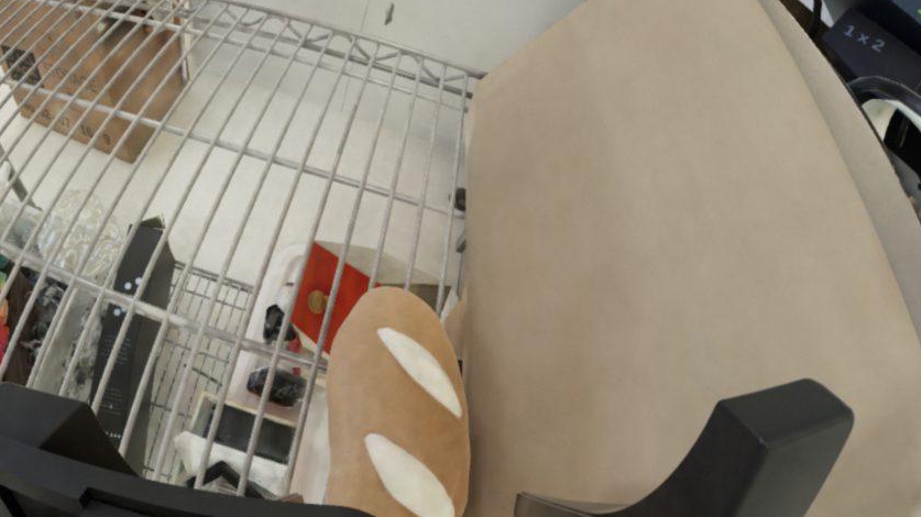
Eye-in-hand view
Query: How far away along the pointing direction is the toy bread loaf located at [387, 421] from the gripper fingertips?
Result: about 3.6cm
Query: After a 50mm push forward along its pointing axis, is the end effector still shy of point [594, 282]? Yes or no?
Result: yes
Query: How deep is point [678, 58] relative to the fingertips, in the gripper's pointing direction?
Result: about 12.0cm
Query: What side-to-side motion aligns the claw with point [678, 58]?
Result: right: 14.4cm
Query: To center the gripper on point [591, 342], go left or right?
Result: right
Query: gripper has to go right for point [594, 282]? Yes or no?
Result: yes
